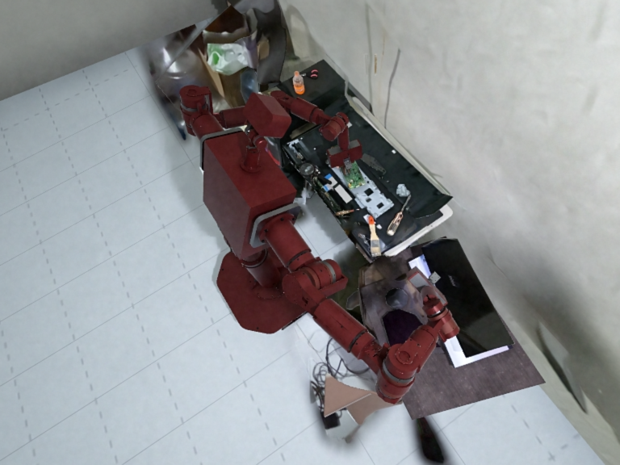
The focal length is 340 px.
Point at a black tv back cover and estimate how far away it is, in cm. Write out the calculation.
Position in the image: (381, 149)
Endpoints: (326, 107), (437, 211)
Size in pixels = sqrt((437 - 326)^2 + (211 - 107)^2) = 152 px
Physical size ≈ 74.1 cm
Depth = focal length * physical size / size in pixels = 340 * 74.1 / 152 = 165.7 cm
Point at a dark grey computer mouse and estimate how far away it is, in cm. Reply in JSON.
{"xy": [399, 301], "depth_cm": 149.9}
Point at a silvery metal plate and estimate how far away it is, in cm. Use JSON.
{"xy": [372, 194], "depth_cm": 153.6}
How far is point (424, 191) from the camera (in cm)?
152.8
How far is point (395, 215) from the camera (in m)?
1.504
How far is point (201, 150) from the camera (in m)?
1.114
